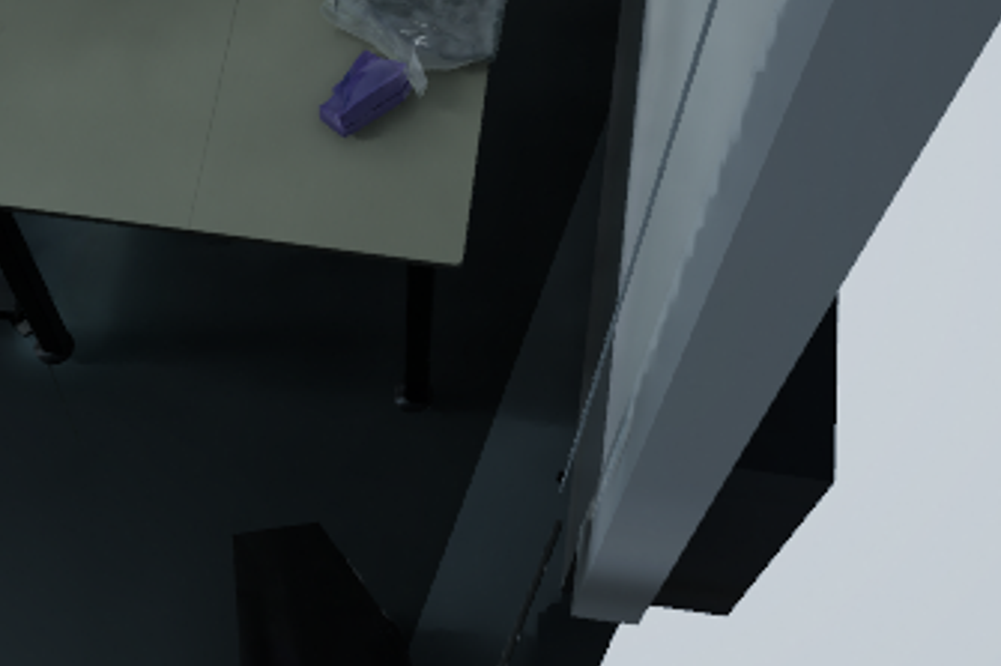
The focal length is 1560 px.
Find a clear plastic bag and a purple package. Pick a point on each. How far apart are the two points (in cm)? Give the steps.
Clear plastic bag: pixel (446, 1), depth: about 237.4 cm
Purple package: pixel (377, 88), depth: about 227.0 cm
Difference in the image plane: about 16.9 cm
Depth difference = 237.4 - 227.0 = 10.4 cm
Distance = sqrt(difference in the image plane^2 + depth difference^2) = sqrt(16.9^2 + 10.4^2) = 19.8 cm
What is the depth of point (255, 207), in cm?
224.6
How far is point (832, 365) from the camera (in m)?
2.161
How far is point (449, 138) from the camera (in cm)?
231.4
